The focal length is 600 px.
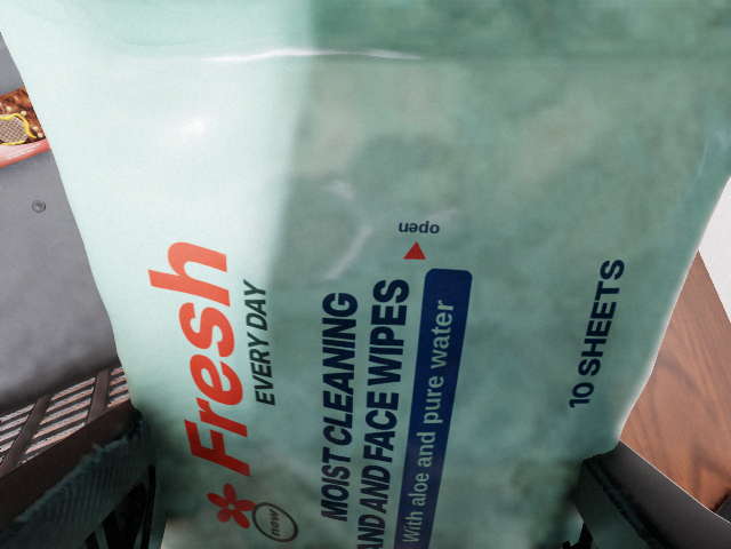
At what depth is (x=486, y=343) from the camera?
0.064m

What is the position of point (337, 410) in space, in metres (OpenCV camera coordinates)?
(-0.003, 0.016, 0.070)

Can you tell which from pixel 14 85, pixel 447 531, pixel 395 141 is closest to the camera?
pixel 395 141

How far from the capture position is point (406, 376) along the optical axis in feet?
0.218

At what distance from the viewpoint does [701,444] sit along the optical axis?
23.27 inches

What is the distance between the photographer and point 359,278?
0.061m

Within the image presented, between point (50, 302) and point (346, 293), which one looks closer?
point (346, 293)

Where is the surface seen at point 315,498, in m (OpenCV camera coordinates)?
(-0.007, 0.030, 0.079)

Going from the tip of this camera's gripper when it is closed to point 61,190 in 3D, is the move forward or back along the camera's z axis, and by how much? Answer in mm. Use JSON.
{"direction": "forward", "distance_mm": 292}

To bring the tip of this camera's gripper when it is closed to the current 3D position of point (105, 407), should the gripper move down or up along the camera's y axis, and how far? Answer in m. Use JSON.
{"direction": "down", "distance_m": 0.041}

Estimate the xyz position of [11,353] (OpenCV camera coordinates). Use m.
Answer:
(-0.222, 0.050, 0.376)

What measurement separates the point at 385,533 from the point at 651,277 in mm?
48

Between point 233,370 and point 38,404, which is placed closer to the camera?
point 233,370

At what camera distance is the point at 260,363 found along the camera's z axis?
68 mm

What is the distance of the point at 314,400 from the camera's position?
0.070 metres

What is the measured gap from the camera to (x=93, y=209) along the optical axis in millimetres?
64

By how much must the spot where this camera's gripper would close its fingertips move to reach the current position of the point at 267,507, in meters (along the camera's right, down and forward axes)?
(-0.013, 0.007, -0.014)

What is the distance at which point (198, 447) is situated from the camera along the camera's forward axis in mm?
82

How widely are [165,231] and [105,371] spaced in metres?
0.350

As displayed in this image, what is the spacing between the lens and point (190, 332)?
69mm

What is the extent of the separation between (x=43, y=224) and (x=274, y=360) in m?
0.375

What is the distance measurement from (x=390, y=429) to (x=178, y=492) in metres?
0.038

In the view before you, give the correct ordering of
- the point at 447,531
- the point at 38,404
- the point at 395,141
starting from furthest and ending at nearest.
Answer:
the point at 38,404
the point at 447,531
the point at 395,141

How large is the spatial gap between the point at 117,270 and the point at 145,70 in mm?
22

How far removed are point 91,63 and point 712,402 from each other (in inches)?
26.40

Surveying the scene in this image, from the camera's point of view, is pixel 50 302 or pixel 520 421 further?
pixel 50 302

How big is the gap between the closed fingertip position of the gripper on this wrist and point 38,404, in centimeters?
32.2
